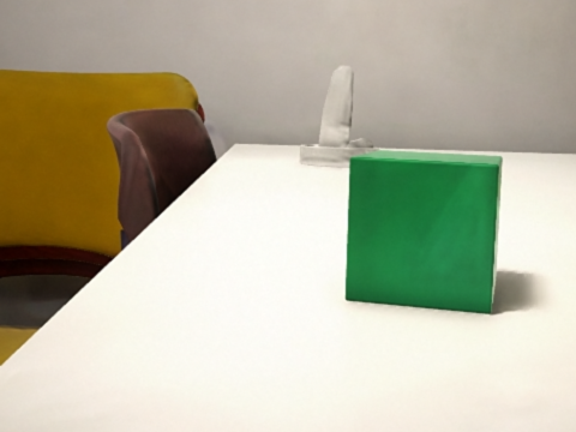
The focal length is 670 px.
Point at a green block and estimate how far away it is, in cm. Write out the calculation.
Position in the image: (449, 209)
Opposite edges: (418, 306), (426, 152)
Apparent size = √((426 − 418)² + (306 − 152)²) = 154 px
Real size ≈ 5.5 cm
Distance = focal length × real size / apparent size = 670 × 5.5 / 154 = 23.9 cm
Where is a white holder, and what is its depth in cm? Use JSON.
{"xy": [341, 95], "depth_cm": 79.7}
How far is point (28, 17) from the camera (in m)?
1.185
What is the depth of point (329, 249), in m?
0.314
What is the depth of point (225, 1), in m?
1.239
